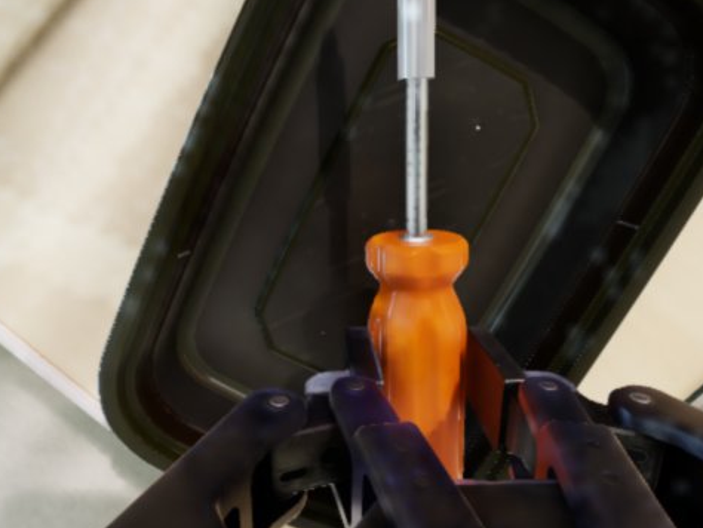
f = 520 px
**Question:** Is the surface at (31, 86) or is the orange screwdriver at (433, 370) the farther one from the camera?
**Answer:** The surface at (31, 86).

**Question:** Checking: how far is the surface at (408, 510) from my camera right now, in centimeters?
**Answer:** 7.7 cm.

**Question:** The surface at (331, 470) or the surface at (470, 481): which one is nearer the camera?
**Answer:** The surface at (470, 481).

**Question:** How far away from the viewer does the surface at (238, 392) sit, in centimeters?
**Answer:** 21.8 cm.

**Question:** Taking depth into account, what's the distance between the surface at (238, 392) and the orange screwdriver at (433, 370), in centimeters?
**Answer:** 10.1 cm.

